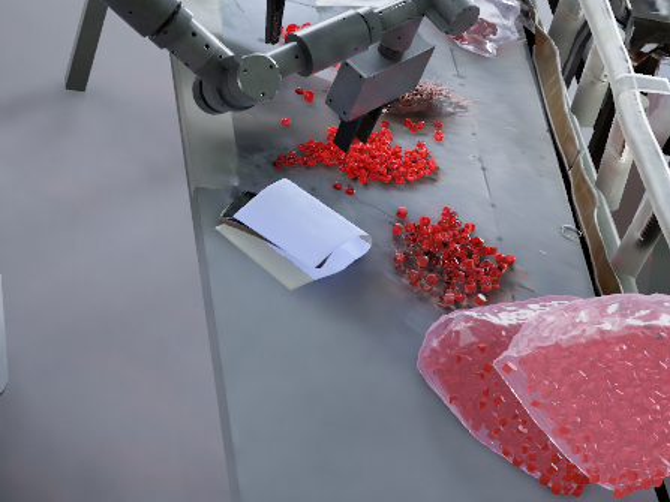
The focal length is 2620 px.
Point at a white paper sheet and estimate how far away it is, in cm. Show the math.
Pixel: (294, 212)
Edges: (252, 199), (339, 271)
Size in the image = √((339 − 252)² + (271 − 199)²) = 113 px
Actual size ≈ 15.4 cm
Distance from the camera = focal length × actual size ÷ size in the image = 2620 × 15.4 ÷ 113 = 357.1 cm
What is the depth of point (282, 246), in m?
3.485
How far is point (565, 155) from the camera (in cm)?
392.3
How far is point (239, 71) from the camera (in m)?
3.139
